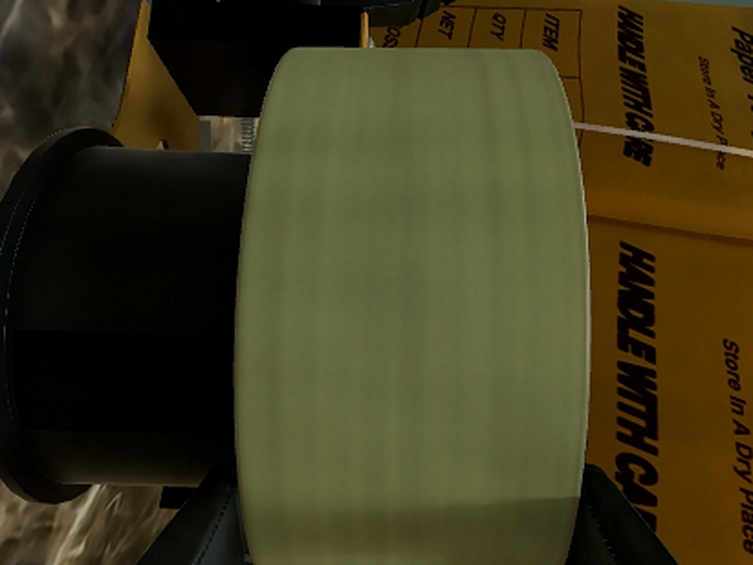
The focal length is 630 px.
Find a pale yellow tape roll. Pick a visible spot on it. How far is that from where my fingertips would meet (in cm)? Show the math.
Where the fingertips would meet: pixel (404, 487), depth ≈ 9.9 cm
Pale yellow tape roll: pixel (471, 406), depth ≈ 8.4 cm
Ahead = object depth − fingertip depth = 8.4 − 9.9 = -1.5 cm
Right of the fingertips ≈ 0.8 cm
Down from the fingertips ≈ -1.7 cm
Total distance = √(ahead² + right² + down²) = √((-1.5)² + 0.8² + (-1.7)²) = 2.4 cm
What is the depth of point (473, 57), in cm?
11.1
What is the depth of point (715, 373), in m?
0.759
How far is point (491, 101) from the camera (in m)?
0.098
